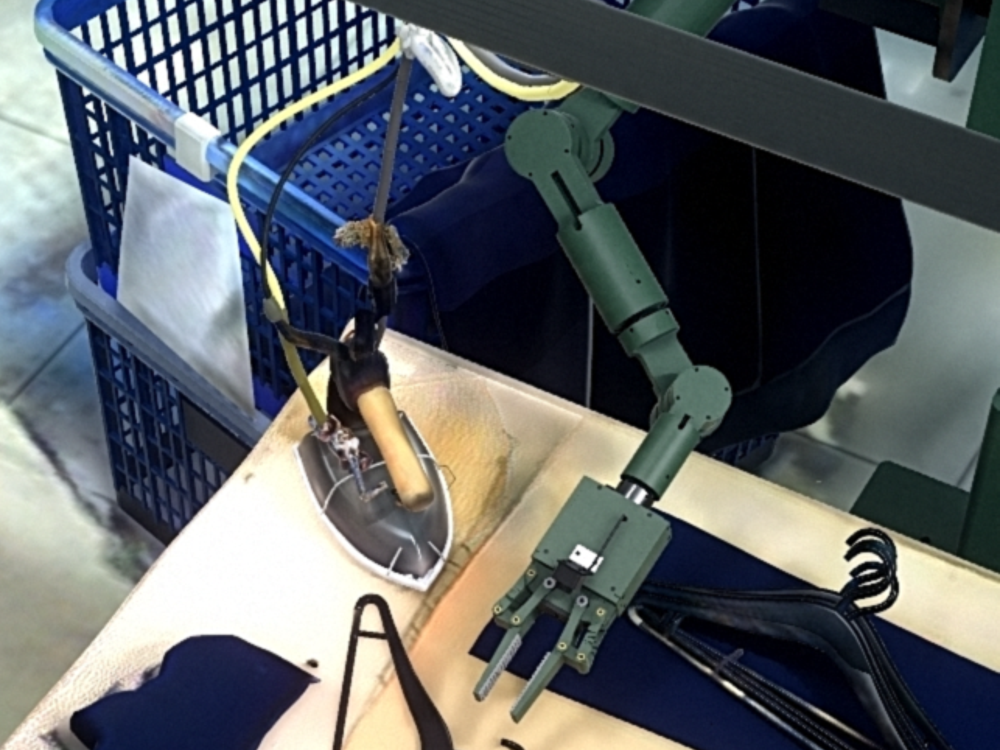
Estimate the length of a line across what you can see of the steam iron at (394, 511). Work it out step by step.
Physical size ≈ 21.8 cm
Endpoints: (326, 390), (433, 580)
Size in pixels = √((433 − 326)² + (580 − 390)²) = 218 px
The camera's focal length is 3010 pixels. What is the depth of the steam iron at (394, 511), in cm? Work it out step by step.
Distance = focal length × physical size / size in pixels = 3010 × 21.8 / 218 = 301.0 cm
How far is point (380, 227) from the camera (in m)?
2.80
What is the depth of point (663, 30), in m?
1.57
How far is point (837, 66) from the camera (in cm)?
350.3
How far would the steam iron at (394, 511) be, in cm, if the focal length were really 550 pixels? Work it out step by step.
Distance = focal length × physical size / size in pixels = 550 × 21.8 / 218 = 55.0 cm
